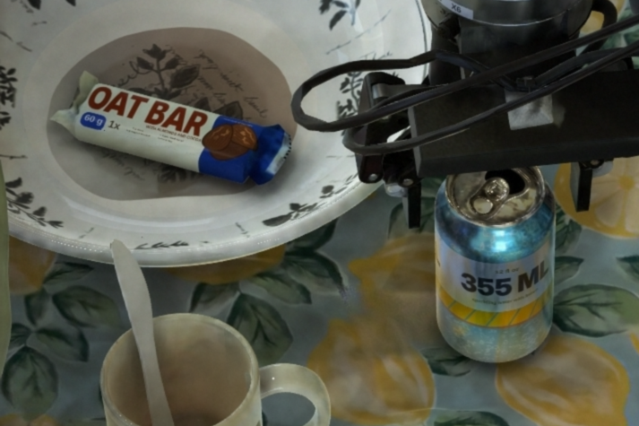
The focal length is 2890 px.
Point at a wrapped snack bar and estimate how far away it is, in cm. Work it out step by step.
Position in the image: (169, 133)
Endpoints: (71, 102), (283, 161)
Size in pixels = √((283 − 71)² + (161 − 102)²) = 220 px
True size ≈ 13.4 cm
Depth = focal length × true size / size in pixels = 2890 × 13.4 / 220 = 176.0 cm
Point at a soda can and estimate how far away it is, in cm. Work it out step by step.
Position in the image: (497, 275)
Endpoints: (435, 264), (554, 264)
Size in pixels = 554 − 435 = 119 px
True size ≈ 6.6 cm
Depth = focal length × true size / size in pixels = 2890 × 6.6 / 119 = 160.3 cm
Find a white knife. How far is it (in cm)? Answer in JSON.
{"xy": [132, 280], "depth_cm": 151.0}
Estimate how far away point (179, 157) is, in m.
1.699
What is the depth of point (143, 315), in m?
1.522
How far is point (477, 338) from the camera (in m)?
1.612
